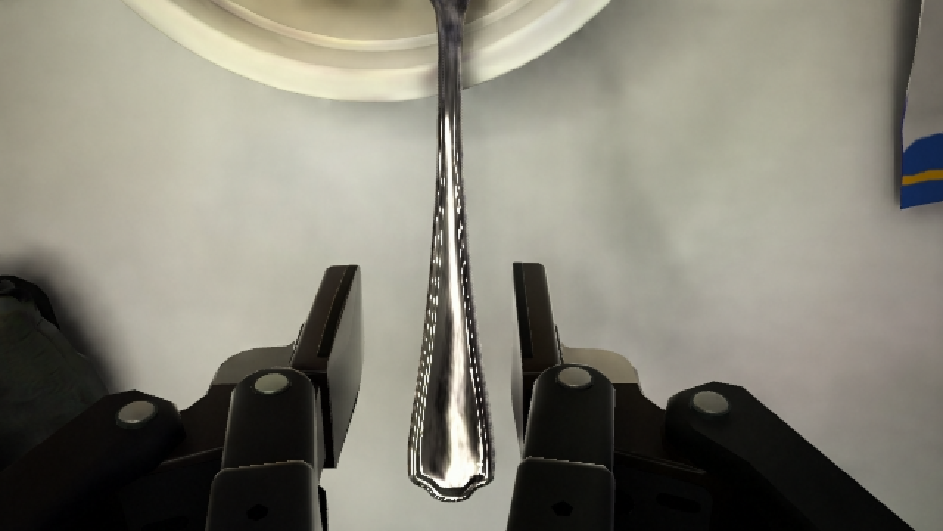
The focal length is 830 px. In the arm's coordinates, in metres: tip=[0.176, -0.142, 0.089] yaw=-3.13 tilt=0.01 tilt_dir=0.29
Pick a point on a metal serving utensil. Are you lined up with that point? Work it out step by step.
Metal serving utensil: at (454, 431)
Going straight down, the gripper lands at: (442, 245)
Gap right in the picture ≈ 0.003 m
Gap up in the picture ≈ -0.038 m
Picture right, in the arm's axes = (cos(yaw), sin(yaw)) = (cos(-3.13), sin(-3.13)) = (-1.000, -0.012)
Picture up, in the arm's axes = (-sin(yaw), cos(yaw)) = (0.012, -1.000)
Move = gap right × picture right + gap up × picture up = 0.003 × (-1.000, -0.012) + (-0.038) × (0.012, -1.000) = (-0.003, 0.038) m
Target = tip + move = (0.176, -0.142) + (-0.003, 0.038) = (0.173, -0.104) m
Length of the move = √((-0.003)² + 0.038²) = 0.038 m
Lined up (within 0.02 m)? 0.038 ≥ 0.02, so no
